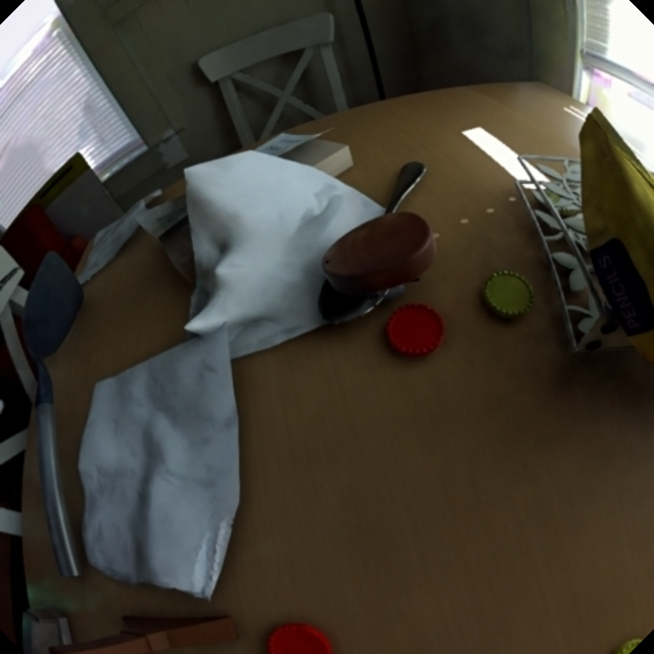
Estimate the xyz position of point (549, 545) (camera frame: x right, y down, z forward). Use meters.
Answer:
(0.105, 0.103, 0.091)

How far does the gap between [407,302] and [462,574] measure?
6.09 inches

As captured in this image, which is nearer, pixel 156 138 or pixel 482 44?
pixel 482 44

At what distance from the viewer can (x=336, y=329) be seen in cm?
18.8

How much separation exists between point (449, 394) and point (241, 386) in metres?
0.123

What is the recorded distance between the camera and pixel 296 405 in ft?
0.555

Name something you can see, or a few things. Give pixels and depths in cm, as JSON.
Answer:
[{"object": "creased strip", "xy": [109, 245], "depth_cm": 34.9}, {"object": "white floral napkin holder", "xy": [607, 338], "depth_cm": 11.5}, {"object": "spatula", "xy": [50, 292], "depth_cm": 25.0}, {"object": "chair", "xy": [321, 28], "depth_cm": 55.2}]

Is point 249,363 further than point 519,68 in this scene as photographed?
No

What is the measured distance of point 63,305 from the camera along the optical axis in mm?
276

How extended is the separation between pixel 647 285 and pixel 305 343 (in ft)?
0.609

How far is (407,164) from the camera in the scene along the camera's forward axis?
0.842 ft

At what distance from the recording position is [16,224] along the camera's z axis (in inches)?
27.78

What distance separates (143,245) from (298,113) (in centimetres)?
88.1

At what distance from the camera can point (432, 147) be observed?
27.2 centimetres

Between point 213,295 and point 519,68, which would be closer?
point 213,295

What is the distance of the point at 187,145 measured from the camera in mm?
898

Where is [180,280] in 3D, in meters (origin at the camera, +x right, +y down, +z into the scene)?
(-0.138, -0.044, 0.265)

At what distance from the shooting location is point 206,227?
0.203m
